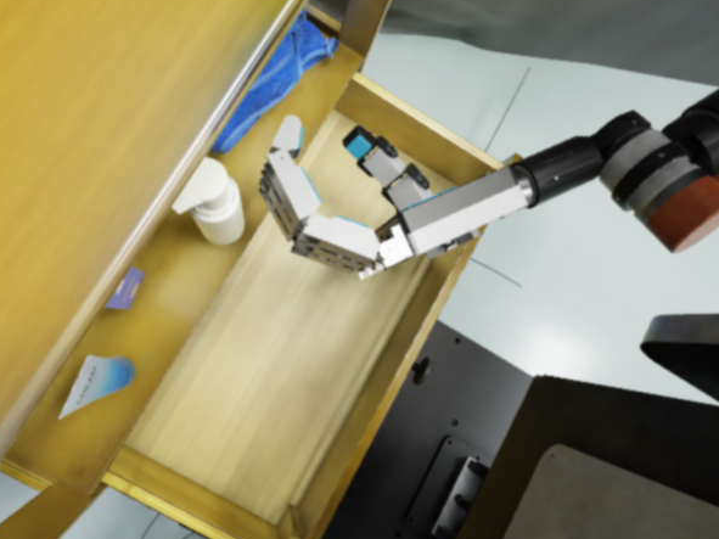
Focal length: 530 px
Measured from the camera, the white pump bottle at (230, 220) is 47cm away.
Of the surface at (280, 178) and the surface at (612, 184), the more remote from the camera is the surface at (612, 184).
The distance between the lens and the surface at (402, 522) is 93cm.
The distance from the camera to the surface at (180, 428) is 66cm.
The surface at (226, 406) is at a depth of 67cm.
